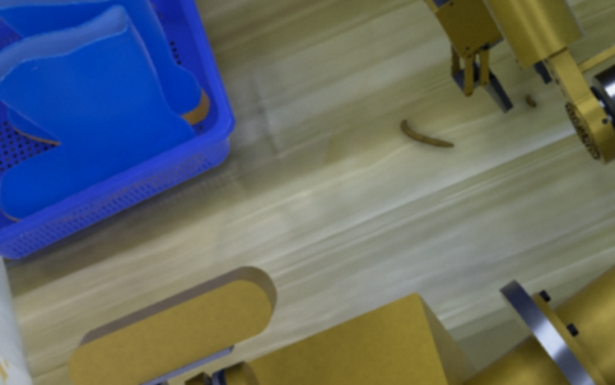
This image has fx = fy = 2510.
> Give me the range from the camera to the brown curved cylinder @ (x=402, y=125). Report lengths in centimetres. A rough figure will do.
264 cm
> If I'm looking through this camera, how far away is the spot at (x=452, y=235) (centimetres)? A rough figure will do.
257 cm
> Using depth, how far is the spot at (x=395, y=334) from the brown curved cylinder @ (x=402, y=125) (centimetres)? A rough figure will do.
74 cm
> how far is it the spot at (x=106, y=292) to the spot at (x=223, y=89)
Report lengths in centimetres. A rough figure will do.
26 cm
